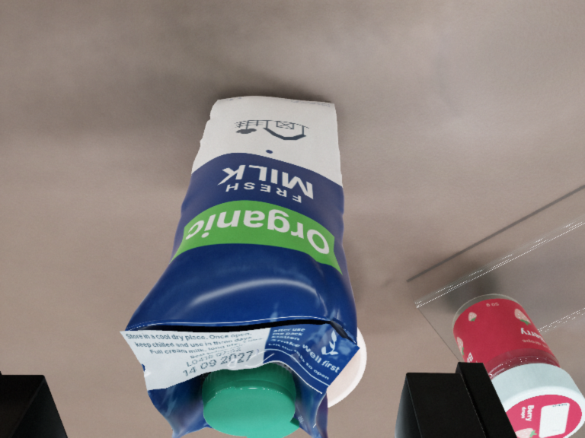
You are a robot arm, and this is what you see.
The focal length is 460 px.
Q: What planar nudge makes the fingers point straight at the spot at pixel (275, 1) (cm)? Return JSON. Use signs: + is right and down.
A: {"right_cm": 0.3, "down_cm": -5.8}
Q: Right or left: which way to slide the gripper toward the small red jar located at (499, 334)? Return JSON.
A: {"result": "right"}
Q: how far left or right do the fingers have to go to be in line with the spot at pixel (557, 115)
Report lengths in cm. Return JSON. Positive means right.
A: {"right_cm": 18.1}
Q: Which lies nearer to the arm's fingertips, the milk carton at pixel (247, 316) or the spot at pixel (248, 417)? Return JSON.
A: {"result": "milk carton"}
